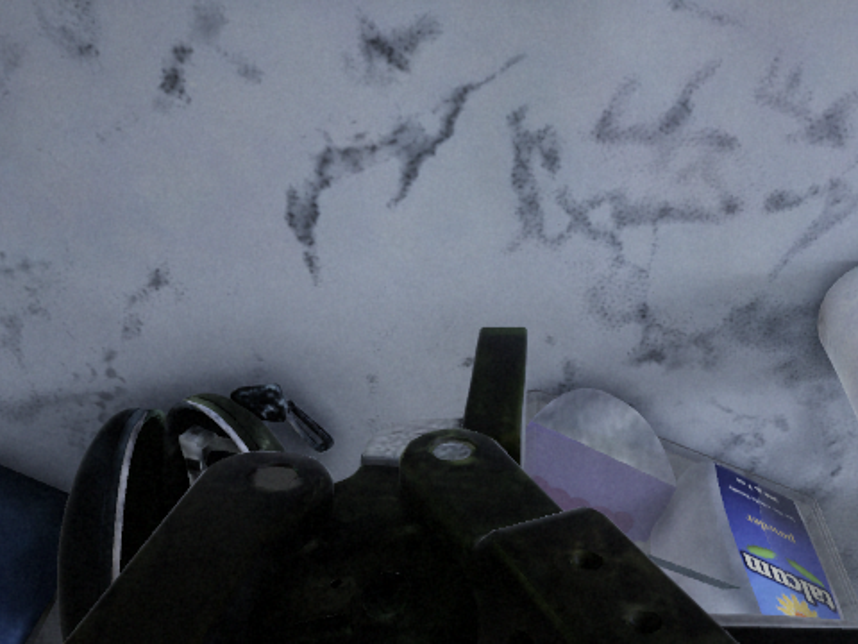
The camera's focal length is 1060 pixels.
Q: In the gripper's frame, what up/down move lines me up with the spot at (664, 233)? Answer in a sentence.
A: The up/down move of the end effector in its own frame that lines it up with the spot at (664, 233) is 4.9 centimetres down.
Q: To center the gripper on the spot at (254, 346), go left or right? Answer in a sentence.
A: From the hand's current position, the spot at (254, 346) is to the left.
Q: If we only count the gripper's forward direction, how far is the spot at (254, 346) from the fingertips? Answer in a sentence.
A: The along-axis distance from the fingertips to the spot at (254, 346) works out to 24.4 centimetres.
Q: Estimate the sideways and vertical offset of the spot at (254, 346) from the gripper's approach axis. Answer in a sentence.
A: To line the gripper up with the spot at (254, 346) in its own frame, it should move 14.7 centimetres left and 9.7 centimetres down.
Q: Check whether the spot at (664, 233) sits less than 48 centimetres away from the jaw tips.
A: Yes
